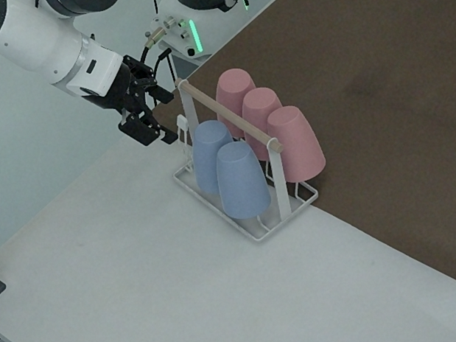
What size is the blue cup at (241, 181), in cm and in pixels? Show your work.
True size ≈ 12.2 cm
Opposite edges: (232, 142), (251, 218)
Size in the image = sqrt((251 - 232)^2 + (218 - 142)^2) = 78 px
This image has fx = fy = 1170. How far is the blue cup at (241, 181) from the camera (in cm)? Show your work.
Distance = focal length * true size / size in the image = 1170 * 12.2 / 78 = 183.0 cm
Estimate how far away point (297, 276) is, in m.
1.80
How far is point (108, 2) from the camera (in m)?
1.62
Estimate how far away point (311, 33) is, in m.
2.20
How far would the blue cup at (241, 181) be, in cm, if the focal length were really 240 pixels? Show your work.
Distance = focal length * true size / size in the image = 240 * 12.2 / 78 = 37.5 cm
